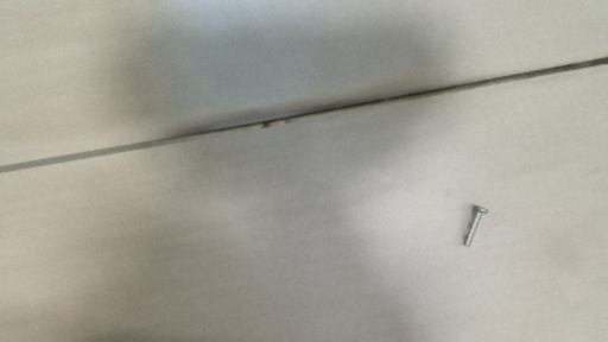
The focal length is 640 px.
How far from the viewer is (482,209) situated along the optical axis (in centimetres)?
19.9

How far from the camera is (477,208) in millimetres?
199
